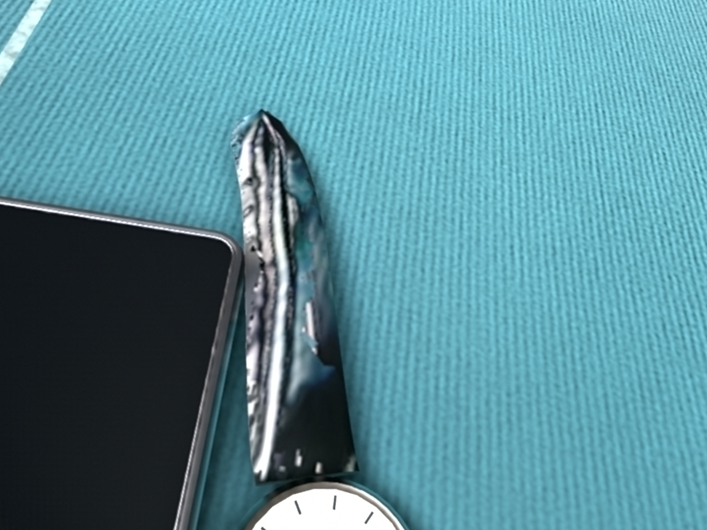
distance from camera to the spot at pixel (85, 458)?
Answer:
Depth: 10.0 centimetres.
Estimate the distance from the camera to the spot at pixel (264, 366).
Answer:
11.6 centimetres, roughly.
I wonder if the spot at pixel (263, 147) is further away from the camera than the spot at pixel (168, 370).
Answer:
Yes.
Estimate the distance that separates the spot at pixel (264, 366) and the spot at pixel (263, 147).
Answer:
Straight line: 6.0 centimetres.
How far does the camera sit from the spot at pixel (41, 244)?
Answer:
12.0 centimetres from the camera.
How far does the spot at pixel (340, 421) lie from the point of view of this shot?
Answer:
Depth: 11.4 centimetres.
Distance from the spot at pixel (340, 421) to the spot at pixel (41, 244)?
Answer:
About 6.8 centimetres.
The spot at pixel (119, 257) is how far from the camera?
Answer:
Approximately 12.1 centimetres.
